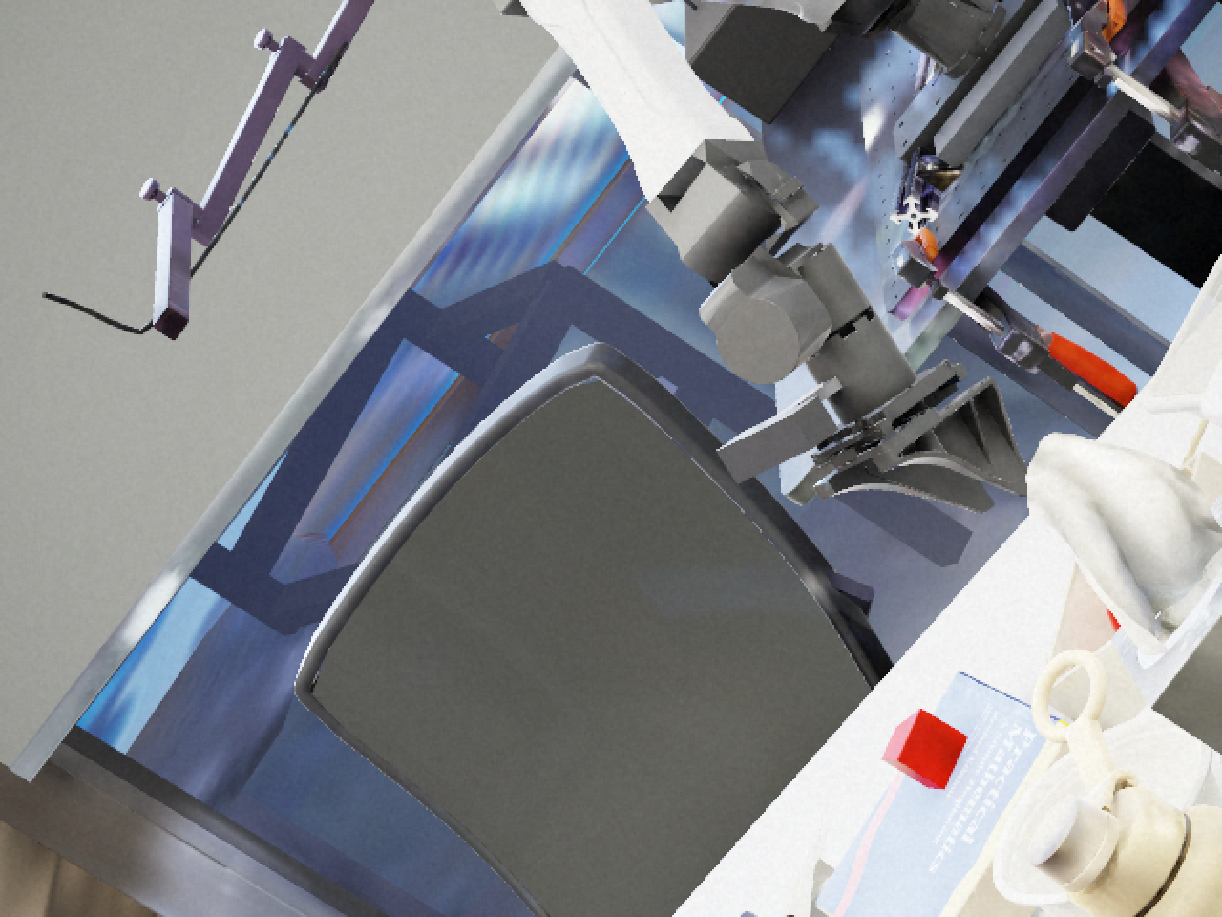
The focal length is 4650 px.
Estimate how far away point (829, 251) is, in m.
2.95
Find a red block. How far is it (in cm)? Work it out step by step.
Location: (934, 742)
Edge pixels: (894, 729), (954, 765)
Size in the image = sqrt((954 - 894)^2 + (765 - 729)^2) = 70 px
True size ≈ 4.6 cm
Distance from the camera = focal length * true size / size in the image = 4650 * 4.6 / 70 = 305.6 cm
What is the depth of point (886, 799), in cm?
308.0
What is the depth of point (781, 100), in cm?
390.2
